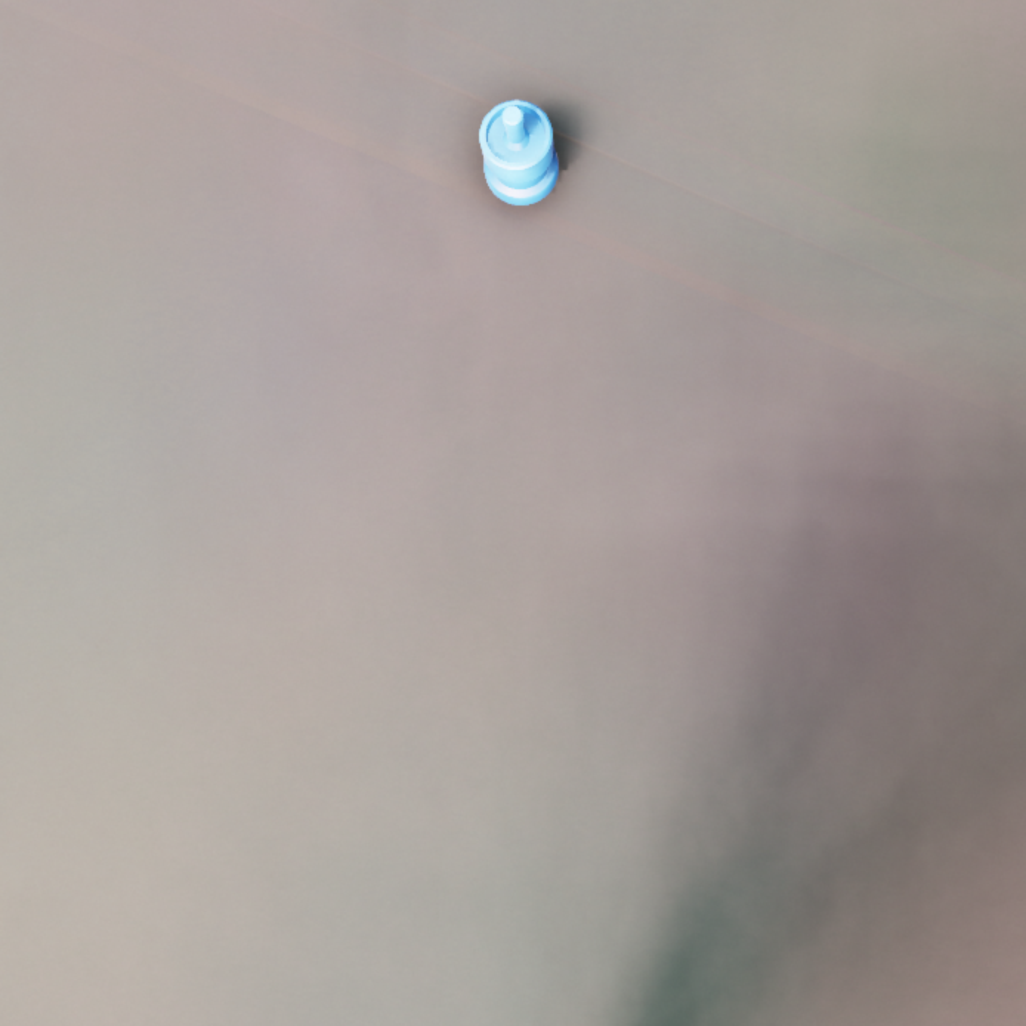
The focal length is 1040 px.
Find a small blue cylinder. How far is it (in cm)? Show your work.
Position in the image: (512, 124)
Opposite edges: (508, 100), (528, 203)
Size in the image = √((528 − 508)² + (203 − 100)²) = 105 px
Real size ≈ 1.9 cm
Depth = focal length × real size / size in the image = 1040 × 1.9 / 105 = 18.8 cm
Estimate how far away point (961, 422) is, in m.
0.194
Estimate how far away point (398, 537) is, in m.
0.194
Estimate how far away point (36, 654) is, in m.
0.194
